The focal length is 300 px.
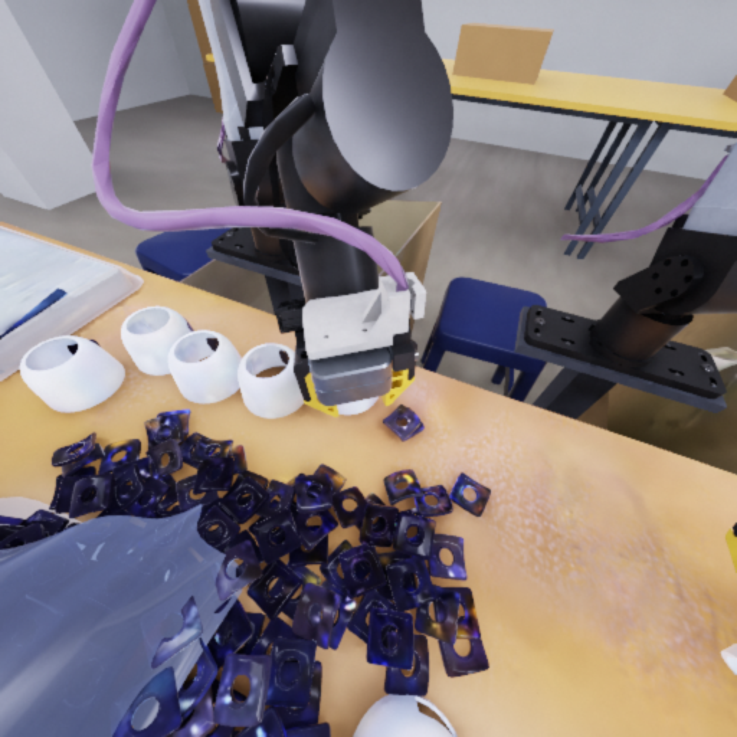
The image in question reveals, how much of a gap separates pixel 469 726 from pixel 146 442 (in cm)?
31.0

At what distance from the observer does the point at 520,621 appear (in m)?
0.205

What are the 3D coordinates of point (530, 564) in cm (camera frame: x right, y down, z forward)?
(12.1, 14.6, 22.5)

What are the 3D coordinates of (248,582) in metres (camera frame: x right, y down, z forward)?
(-0.079, 0.141, 0.200)

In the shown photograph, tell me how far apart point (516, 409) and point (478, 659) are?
0.668 feet

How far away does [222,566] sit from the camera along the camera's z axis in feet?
0.669

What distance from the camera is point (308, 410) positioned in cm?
30.0

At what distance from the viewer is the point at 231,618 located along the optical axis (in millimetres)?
189

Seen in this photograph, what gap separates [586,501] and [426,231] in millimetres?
673

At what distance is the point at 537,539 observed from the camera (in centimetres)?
23.7

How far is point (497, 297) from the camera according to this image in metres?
0.887

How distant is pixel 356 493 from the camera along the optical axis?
243 millimetres

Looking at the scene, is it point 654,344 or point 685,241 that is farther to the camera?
point 654,344

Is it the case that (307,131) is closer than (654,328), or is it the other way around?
(307,131)

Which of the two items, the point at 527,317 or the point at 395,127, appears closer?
the point at 395,127

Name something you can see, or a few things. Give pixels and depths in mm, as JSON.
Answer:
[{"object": "white housing", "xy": [77, 385], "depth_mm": 274}]

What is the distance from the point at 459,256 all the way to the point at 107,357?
187.0 centimetres

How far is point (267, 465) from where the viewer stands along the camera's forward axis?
10.40 inches
